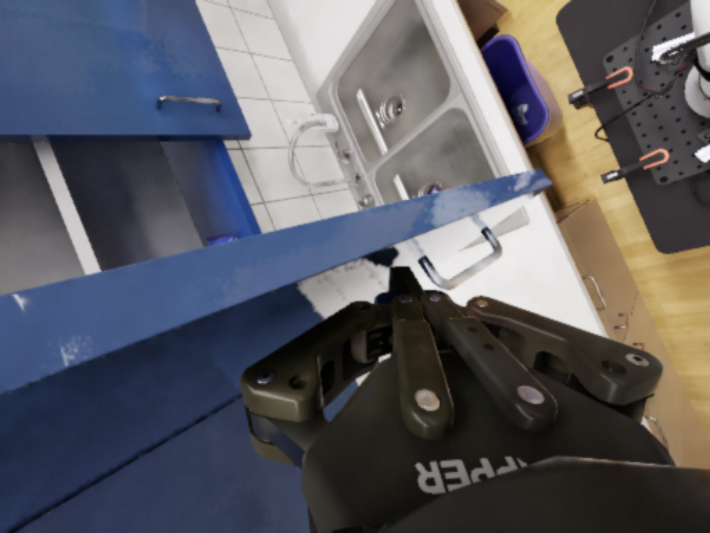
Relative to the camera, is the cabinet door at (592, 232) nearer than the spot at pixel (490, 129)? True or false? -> False
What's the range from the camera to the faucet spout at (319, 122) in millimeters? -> 962 mm
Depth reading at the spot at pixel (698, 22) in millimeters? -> 315 mm
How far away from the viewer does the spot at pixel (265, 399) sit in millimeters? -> 79 mm
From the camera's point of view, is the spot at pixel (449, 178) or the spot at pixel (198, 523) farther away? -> The spot at pixel (449, 178)
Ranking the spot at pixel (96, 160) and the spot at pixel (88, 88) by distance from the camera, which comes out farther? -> The spot at pixel (96, 160)
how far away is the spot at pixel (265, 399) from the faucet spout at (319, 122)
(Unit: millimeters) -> 1020 mm
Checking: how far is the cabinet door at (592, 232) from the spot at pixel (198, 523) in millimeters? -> 1385 mm
